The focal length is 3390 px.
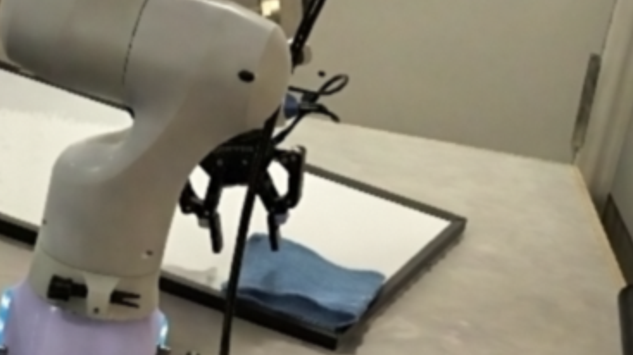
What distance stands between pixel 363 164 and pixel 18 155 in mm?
448

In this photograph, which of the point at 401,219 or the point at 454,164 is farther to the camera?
the point at 454,164

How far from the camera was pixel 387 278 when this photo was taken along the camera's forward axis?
351.8cm

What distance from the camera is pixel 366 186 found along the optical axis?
3.747 m

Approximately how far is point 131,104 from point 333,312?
580mm

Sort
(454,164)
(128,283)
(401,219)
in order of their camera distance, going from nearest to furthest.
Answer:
(128,283)
(401,219)
(454,164)

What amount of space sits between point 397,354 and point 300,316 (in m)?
0.104

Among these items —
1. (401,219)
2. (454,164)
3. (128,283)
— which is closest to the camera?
(128,283)

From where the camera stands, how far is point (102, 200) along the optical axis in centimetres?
287.8

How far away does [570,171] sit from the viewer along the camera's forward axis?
3995 millimetres

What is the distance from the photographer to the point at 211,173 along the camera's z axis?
3402 mm

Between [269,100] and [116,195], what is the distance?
15.6cm

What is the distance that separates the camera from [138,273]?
291.5 centimetres

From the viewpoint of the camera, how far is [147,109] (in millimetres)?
2851

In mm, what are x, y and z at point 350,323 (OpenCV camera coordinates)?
(34, 144, 3352)

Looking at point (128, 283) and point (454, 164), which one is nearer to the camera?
point (128, 283)

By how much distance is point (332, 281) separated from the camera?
11.348 feet

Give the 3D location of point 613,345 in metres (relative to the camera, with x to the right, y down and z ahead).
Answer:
(0.307, 0.174, 3.517)

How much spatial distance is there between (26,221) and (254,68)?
676 mm

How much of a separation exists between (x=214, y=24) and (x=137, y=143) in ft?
0.401

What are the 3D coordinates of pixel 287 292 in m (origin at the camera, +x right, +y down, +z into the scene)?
(-0.029, 0.114, 3.357)

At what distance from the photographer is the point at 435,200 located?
149.70 inches
